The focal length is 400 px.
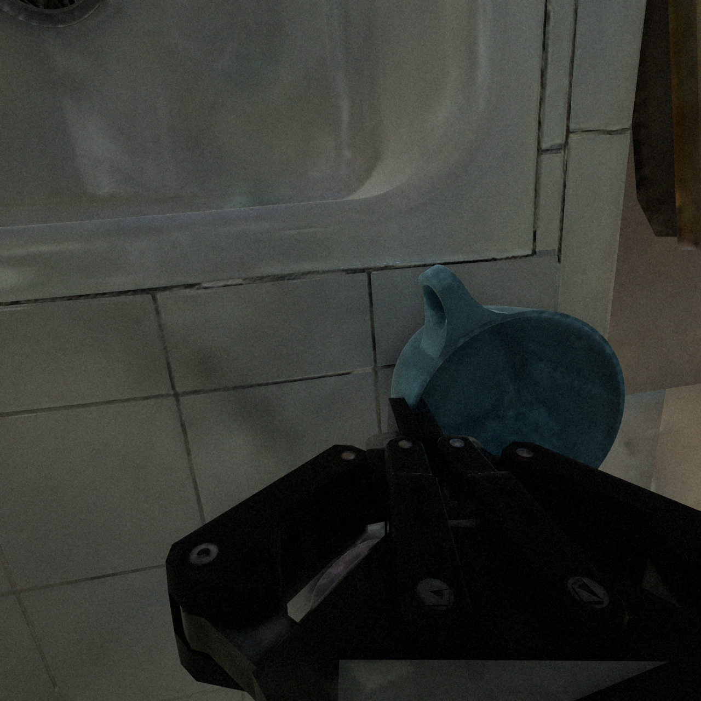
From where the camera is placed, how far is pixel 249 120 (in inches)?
14.22

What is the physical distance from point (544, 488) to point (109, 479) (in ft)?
0.74

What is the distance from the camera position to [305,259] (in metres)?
0.21

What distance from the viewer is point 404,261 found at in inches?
8.57

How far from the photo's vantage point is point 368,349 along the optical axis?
229 mm

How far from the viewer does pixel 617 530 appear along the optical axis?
0.354ft

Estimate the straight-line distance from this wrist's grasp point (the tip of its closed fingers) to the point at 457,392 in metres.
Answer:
0.07

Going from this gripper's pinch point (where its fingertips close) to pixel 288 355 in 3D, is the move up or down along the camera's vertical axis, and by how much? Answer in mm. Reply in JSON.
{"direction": "up", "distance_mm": 27}

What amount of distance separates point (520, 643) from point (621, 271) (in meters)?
1.48

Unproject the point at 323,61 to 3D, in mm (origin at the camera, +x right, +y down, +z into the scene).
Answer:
(-24, -258, 355)

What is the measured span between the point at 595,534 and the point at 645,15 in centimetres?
53.7

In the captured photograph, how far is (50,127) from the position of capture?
340 mm

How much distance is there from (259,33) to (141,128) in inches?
5.21

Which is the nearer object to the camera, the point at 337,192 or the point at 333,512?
the point at 333,512

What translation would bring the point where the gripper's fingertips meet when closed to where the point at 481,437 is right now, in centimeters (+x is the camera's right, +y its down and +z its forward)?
(5.0, 2.0, 5.7)

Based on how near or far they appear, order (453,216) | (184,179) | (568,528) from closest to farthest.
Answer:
(568,528), (453,216), (184,179)

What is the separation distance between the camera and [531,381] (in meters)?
0.22

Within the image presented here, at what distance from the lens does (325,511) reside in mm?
122

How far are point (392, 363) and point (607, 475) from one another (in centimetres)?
13.7

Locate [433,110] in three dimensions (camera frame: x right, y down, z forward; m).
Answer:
(0.050, -0.144, 0.238)

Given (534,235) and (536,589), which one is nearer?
(536,589)

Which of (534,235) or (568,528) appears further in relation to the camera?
(534,235)

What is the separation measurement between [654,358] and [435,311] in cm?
157.1

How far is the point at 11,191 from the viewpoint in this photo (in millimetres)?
347

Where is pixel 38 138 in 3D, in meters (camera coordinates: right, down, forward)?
(-0.268, -0.182, 0.341)

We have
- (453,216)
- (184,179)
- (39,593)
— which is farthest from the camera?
(184,179)

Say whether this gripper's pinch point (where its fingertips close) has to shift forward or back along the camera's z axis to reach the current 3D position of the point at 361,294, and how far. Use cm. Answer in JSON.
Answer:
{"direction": "forward", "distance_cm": 5.0}
